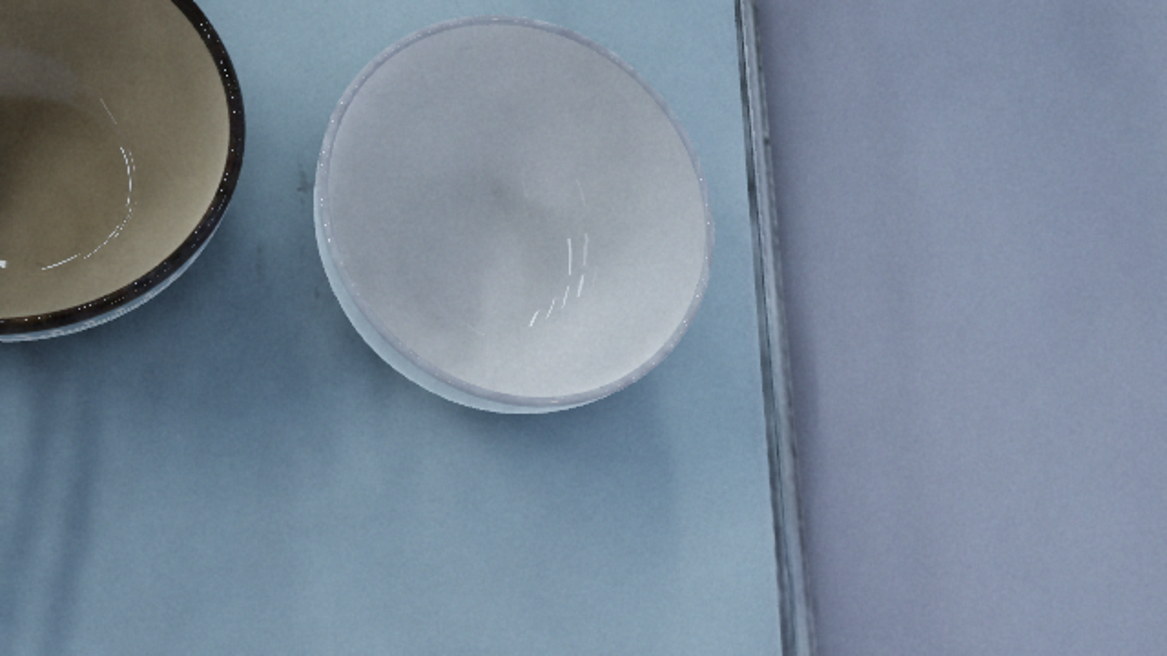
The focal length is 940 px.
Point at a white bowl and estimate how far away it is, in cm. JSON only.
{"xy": [535, 245], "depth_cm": 32.7}
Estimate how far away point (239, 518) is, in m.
0.279
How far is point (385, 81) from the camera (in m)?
0.275
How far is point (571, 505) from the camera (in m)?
0.318
